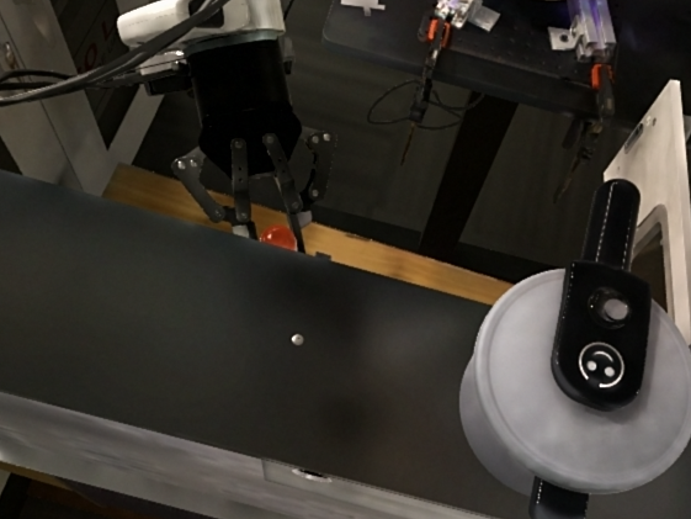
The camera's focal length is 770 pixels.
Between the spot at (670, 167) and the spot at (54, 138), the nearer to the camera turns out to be the spot at (670, 167).
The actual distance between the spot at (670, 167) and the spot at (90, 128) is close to 134 cm.
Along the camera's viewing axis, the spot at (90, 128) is 168 cm out.
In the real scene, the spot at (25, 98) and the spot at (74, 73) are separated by 115 cm, point to point.
